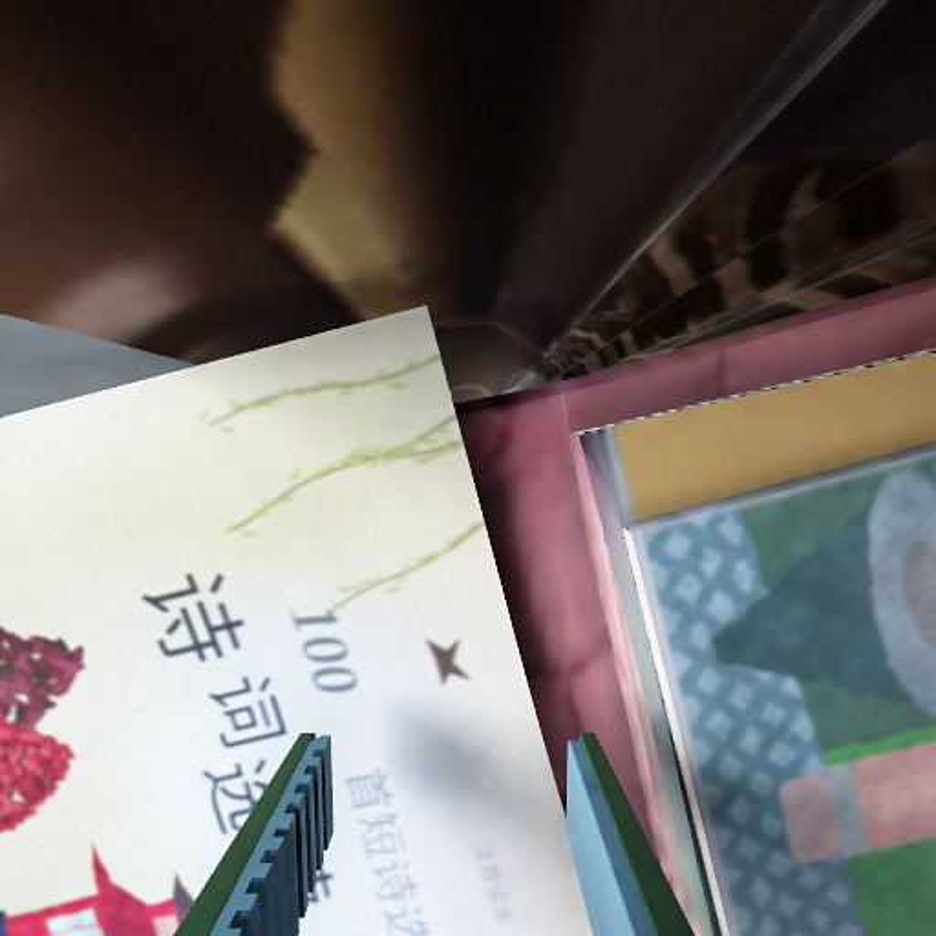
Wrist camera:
**Question:** Where do I need to move, side to side and up and down, to be pointing at point (127, 845)?
**Answer:** Left 9.9 cm / down 4.4 cm.

**Question:** What's the distance between the gripper's fingertips and point (563, 863)?
**Answer:** Approx. 5.6 cm.

**Question:** How far is it, along the gripper's heading, from the fingertips to point (127, 845)?
**Answer:** Approx. 2.4 cm.

**Question:** sideways offset point (141, 390) vs gripper
**Answer:** Left 7.7 cm.

**Question:** Vertical offset of point (141, 390) w.r.t. gripper axis, gripper frame.
**Answer:** Up 9.2 cm.

